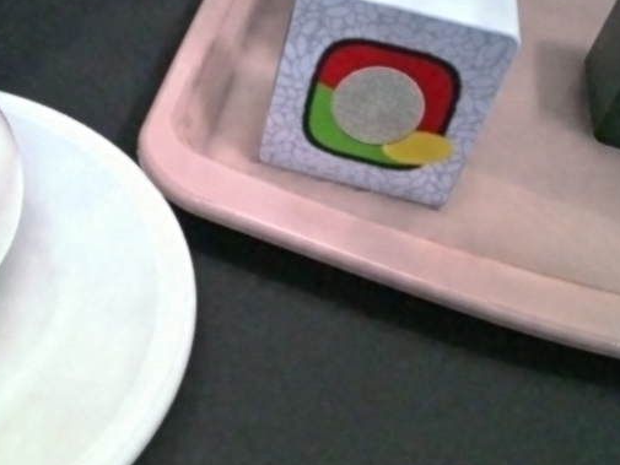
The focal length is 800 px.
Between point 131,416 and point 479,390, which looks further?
point 479,390

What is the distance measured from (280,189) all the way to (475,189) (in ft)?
0.155

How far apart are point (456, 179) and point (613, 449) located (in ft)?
0.170

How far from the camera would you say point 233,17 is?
18.1 centimetres

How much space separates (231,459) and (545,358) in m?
0.058

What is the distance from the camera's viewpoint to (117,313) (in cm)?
11.5

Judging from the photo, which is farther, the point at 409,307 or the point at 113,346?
the point at 409,307

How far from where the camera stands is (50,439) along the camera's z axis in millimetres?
97

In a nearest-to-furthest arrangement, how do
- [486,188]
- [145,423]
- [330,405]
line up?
[145,423]
[330,405]
[486,188]

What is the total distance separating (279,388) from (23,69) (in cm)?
9.3

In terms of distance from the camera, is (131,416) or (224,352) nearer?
(131,416)

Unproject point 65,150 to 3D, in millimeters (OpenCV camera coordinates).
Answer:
(-43, -15, 136)

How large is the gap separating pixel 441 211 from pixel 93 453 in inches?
3.39

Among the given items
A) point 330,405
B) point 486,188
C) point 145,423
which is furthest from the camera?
point 486,188

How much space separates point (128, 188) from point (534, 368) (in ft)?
0.238

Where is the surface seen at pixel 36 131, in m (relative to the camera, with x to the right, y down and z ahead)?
(-0.049, -0.018, 0.138)

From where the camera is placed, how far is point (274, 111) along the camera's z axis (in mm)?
147

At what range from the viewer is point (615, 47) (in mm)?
190

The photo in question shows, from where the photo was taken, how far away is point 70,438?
3.81 inches

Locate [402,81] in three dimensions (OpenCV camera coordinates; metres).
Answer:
(0.015, -0.026, 0.140)

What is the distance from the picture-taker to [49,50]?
173 millimetres

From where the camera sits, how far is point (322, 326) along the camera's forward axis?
132mm

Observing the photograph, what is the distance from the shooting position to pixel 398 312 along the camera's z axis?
13.8 cm
